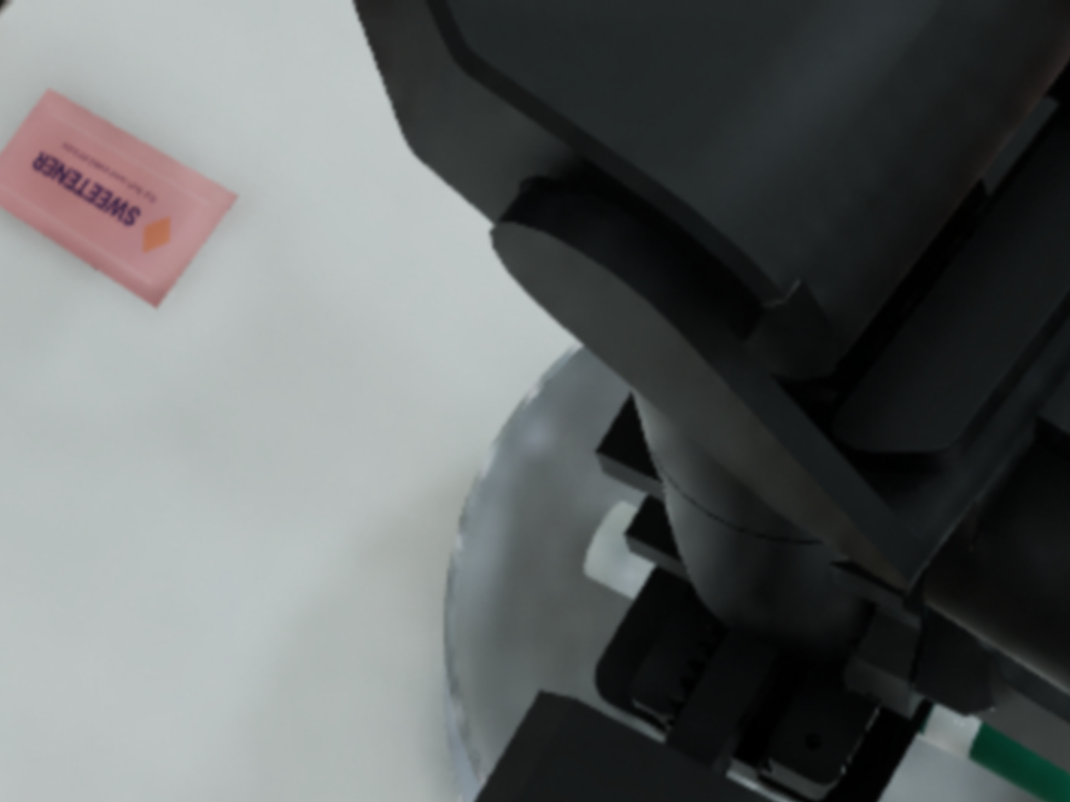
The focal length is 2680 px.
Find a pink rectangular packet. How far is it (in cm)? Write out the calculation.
Location: (144, 223)
Opposite edges: (67, 251), (140, 139)
Size in the image = √((140 − 67)² + (251 − 139)²) = 134 px
True size ≈ 3.6 cm
Distance = focal length × true size / size in the image = 2680 × 3.6 / 134 = 72.0 cm
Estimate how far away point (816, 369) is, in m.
0.348
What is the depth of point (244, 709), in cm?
66.2
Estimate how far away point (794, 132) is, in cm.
32.0
